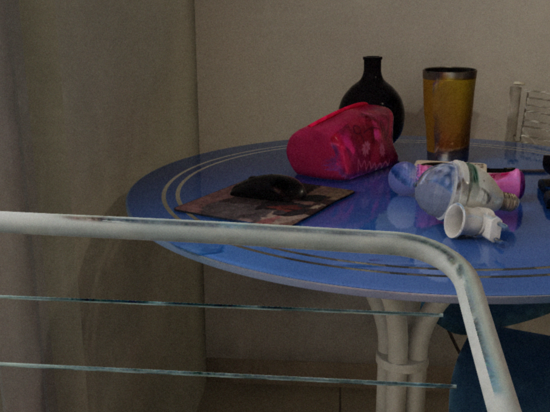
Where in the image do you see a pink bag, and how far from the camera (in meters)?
(352, 143), 1.175 meters

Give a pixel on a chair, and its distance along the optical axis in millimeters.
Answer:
(514,94), 1691 millimeters

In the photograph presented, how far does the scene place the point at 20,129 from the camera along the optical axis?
37.53 inches

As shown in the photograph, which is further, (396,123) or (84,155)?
(396,123)

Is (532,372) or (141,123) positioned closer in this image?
(532,372)

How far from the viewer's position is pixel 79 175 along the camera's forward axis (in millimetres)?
1035

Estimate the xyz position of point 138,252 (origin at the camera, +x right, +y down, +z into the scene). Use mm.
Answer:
(-254, 87, 1352)

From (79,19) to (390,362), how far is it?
0.72 metres

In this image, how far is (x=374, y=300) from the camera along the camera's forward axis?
1.21m

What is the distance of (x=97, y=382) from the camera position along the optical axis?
113.2 cm

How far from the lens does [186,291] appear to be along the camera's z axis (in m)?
1.79

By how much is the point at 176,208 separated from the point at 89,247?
6.63 inches

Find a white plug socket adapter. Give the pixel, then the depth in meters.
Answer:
(478, 218), 0.876 meters

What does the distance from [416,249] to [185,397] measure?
1421 mm

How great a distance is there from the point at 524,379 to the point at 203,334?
1.06 m

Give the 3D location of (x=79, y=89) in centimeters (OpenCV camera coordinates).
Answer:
(-27.8, -16.6, 102.8)

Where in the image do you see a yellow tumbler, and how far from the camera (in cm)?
(443,105), 124.9 cm

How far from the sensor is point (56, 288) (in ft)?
3.43

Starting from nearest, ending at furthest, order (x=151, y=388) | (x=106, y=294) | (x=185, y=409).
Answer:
(x=106, y=294)
(x=151, y=388)
(x=185, y=409)

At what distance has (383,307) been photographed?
3.967 ft

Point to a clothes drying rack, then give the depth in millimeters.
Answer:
(458,266), 463 millimeters

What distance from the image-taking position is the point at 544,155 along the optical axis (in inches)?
45.84

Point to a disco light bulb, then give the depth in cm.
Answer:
(453, 181), 90.3 cm
